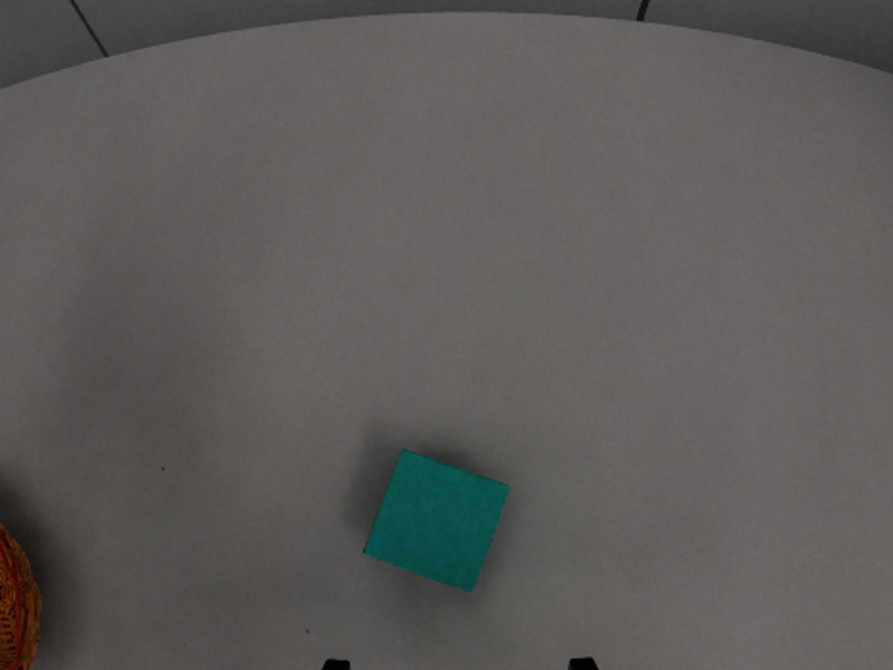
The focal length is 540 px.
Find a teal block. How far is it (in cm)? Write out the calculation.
Position in the image: (452, 531)
Endpoints: (382, 501), (491, 539)
Apparent span = √((491 - 382)² + (539 - 501)²) = 115 px
Actual span ≈ 3.9 cm
Depth = focal length · actual span / apparent span = 540 · 3.9 / 115 = 18.3 cm
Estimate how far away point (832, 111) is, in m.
0.293
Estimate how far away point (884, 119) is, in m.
0.294
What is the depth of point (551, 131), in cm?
28.0
